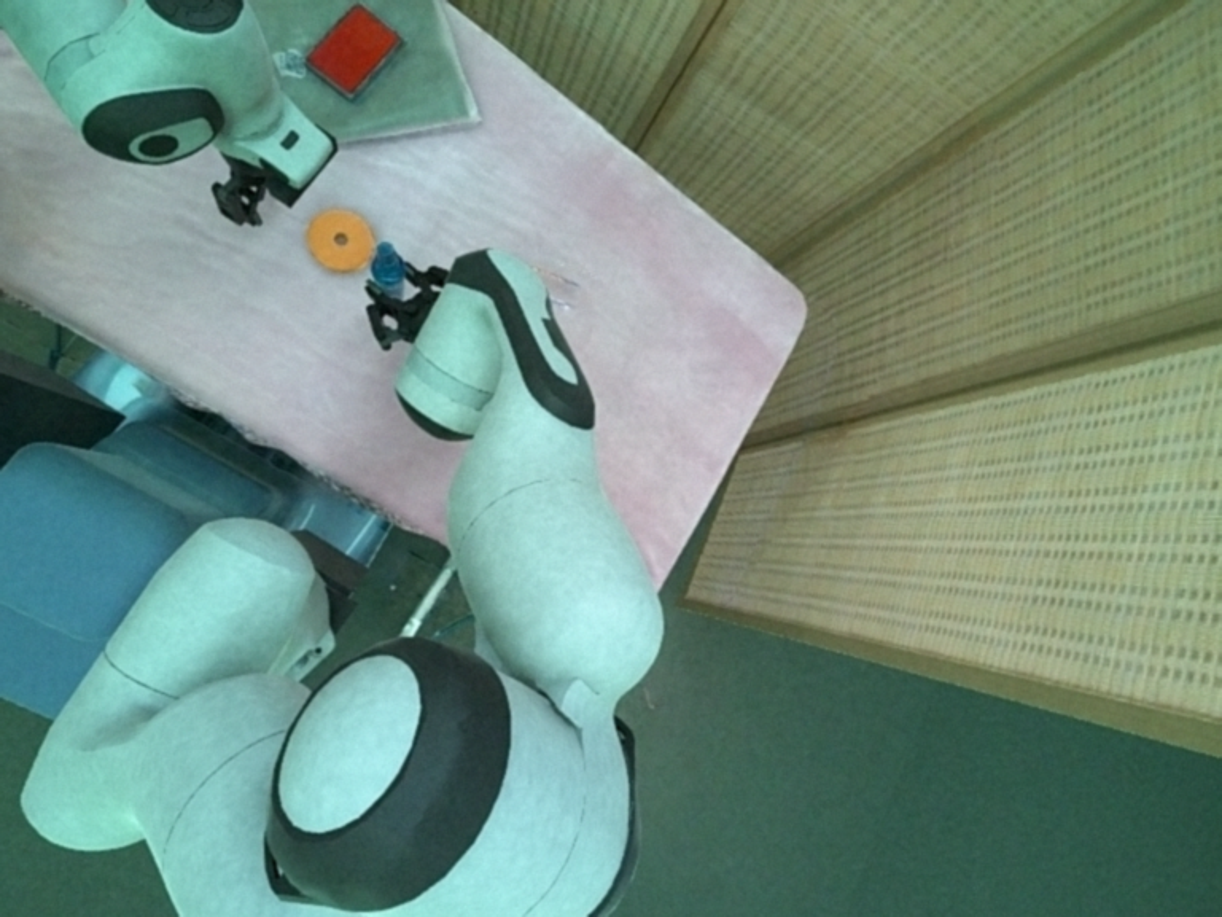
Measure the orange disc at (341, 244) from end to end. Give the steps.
Real size ≈ 9.0 cm
Endpoints: (341, 210), (341, 272)
Size in pixels = 272 − 210 = 62 px
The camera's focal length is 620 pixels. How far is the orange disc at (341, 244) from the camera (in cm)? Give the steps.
Distance = focal length × real size / size in pixels = 620 × 9.0 / 62 = 90.0 cm
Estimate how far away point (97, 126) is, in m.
0.51
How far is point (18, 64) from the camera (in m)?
0.78
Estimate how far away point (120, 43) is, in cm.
49.4
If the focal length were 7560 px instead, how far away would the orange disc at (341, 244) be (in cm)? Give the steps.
Distance = focal length × real size / size in pixels = 7560 × 9.0 / 62 = 1097.4 cm
